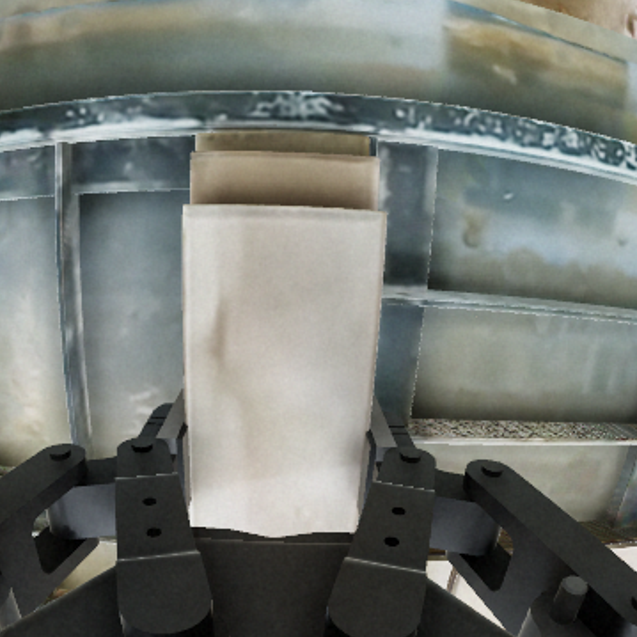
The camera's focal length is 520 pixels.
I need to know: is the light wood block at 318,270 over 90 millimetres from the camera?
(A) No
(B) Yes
B
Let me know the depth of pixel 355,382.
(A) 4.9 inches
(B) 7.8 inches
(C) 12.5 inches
A
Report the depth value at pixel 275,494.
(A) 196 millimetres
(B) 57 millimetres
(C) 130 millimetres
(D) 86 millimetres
C
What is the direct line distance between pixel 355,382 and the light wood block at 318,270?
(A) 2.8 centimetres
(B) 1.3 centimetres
A
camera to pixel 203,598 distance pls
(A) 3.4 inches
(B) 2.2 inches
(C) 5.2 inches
B
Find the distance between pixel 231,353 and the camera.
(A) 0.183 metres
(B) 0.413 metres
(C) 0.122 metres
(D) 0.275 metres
C
